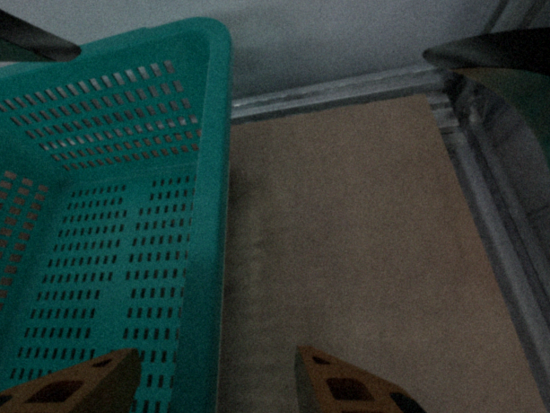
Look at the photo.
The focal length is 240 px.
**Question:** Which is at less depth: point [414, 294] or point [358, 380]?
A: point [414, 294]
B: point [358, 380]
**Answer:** B

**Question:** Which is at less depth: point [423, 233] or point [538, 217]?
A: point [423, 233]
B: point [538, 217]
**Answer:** A

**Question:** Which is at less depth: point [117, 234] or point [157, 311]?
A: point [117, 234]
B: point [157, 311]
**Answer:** B

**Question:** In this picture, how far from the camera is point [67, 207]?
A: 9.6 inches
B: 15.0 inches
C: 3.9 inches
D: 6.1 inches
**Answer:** A

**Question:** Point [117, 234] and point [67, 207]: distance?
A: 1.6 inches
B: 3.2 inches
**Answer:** B

